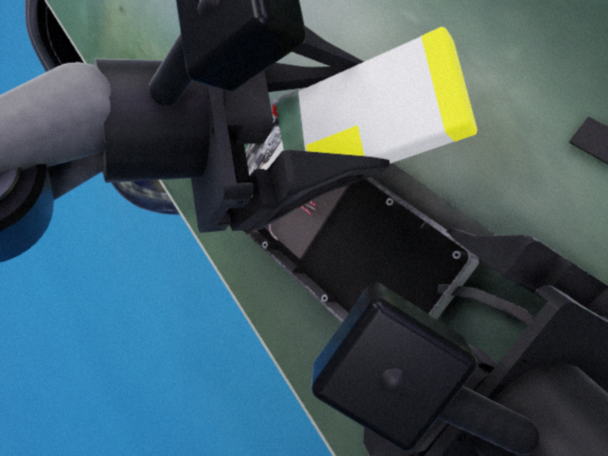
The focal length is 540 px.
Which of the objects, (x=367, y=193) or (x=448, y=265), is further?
(x=367, y=193)

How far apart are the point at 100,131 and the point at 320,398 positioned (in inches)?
5.57

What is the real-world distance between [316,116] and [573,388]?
18.8 centimetres

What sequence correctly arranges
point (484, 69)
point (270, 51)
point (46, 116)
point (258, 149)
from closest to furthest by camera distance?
point (270, 51)
point (46, 116)
point (484, 69)
point (258, 149)

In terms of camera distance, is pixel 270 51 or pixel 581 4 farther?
pixel 581 4

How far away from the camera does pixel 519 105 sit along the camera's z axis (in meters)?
0.308

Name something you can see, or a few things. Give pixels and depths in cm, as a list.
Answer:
- white battery pack [338,109]: 30.4 cm
- dark grey flat cable [468,294]: 29.5 cm

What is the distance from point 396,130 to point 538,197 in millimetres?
88

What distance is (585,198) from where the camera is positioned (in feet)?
0.934

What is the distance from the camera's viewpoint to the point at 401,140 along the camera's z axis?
282 mm

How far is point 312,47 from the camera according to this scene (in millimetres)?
279

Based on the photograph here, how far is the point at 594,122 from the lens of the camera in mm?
284

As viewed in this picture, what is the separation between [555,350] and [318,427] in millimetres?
177

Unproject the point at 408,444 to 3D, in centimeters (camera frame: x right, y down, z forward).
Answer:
(3.5, 7.3, 18.3)

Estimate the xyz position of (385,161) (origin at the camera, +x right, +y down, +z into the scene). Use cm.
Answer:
(4.4, -3.6, 29.2)

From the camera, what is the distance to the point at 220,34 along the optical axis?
179mm

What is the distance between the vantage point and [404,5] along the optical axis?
35.4 centimetres

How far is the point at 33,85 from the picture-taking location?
214 mm
